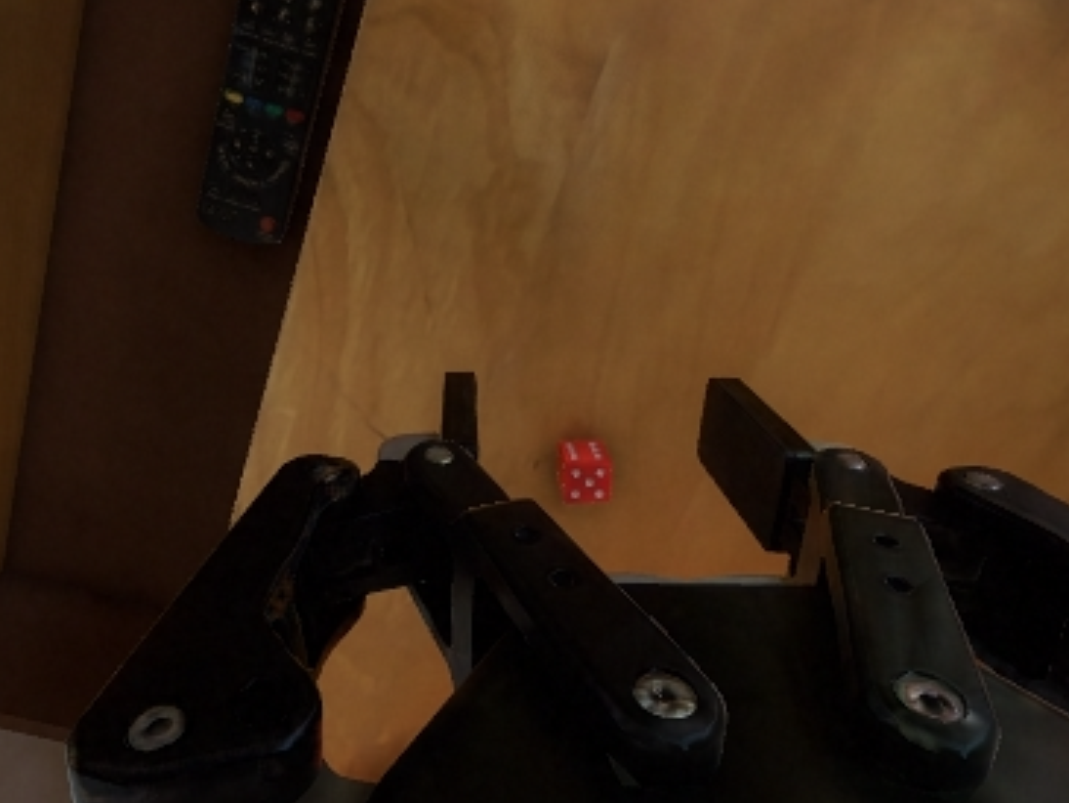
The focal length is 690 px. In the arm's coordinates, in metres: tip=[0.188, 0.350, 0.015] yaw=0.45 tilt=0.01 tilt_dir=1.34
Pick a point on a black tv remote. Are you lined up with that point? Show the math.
Black tv remote: pixel (279, 1)
Where the gripper would land: (554, 342)
Offset right in the image ≈ -0.120 m
Offset up in the image ≈ 0.118 m
Image right, in the arm's axes = (cos(yaw), sin(yaw)) = (cos(0.45), sin(0.45)) = (0.900, 0.435)
Image up, in the arm's axes = (-sin(yaw), cos(yaw)) = (-0.435, 0.900)
Move = offset right × image right + offset up × image up = -0.120 × (0.900, 0.435) + 0.118 × (-0.435, 0.900) = (-0.159, 0.054) m
New position = tip + move = (0.188, 0.350) + (-0.159, 0.054) = (0.029, 0.404) m
Length of the move = √((-0.159)² + 0.054²) = 0.168 m
Lined up (within 0.02 m)? 0.168 ≥ 0.02, so no
